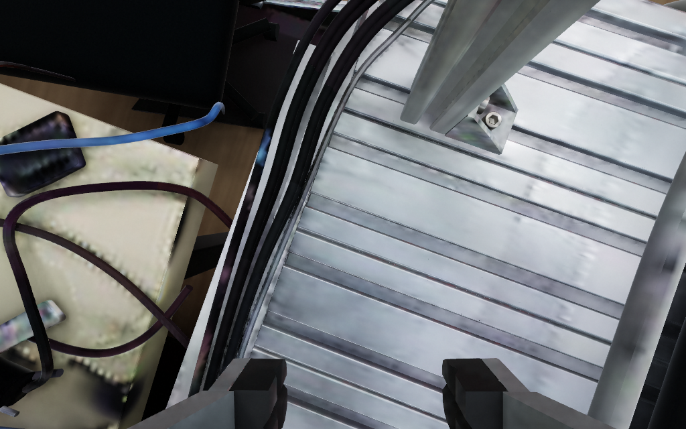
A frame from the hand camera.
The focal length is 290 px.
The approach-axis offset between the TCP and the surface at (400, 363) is 9.9 cm.
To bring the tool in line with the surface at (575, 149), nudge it right.
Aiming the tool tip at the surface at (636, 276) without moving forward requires 12.6 cm to the right and 1.9 cm up.
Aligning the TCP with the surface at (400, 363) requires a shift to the right.
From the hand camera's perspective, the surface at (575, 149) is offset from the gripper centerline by 8.6 cm up.
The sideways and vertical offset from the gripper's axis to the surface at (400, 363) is 2.7 cm to the right and 5.0 cm down.
